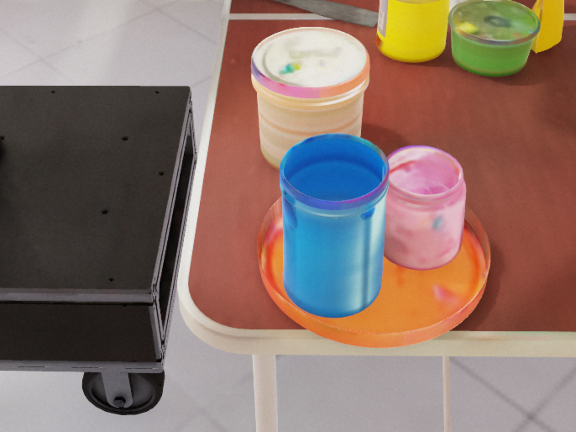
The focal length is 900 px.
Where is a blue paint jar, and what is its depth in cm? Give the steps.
Location: (336, 226)
Endpoints: (334, 133), (334, 318)
Size in pixels = 318 − 133 = 185 px
Physical size ≈ 17.6 cm
Depth = focal length × physical size ÷ size in pixels = 900 × 17.6 ÷ 185 = 85.6 cm
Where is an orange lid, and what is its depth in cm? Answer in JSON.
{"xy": [400, 304], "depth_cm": 88.1}
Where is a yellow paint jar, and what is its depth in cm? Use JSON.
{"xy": [404, 5], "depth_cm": 118.9}
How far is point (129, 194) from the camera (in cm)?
145.5
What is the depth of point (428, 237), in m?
0.889
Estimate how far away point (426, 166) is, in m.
0.947
